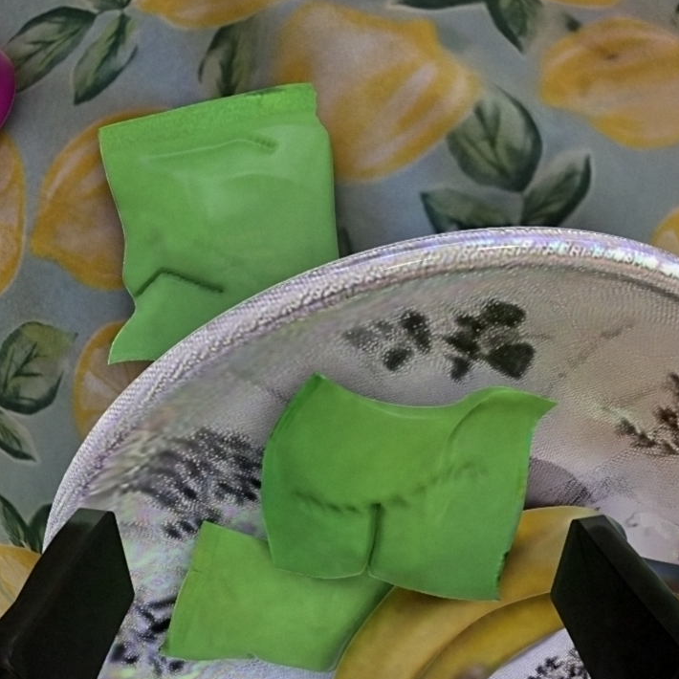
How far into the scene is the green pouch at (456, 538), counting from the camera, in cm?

approx. 12.7 centimeters

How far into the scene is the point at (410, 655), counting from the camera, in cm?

approx. 16.0 centimeters

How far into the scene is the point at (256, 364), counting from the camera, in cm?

approx. 11.9 centimeters

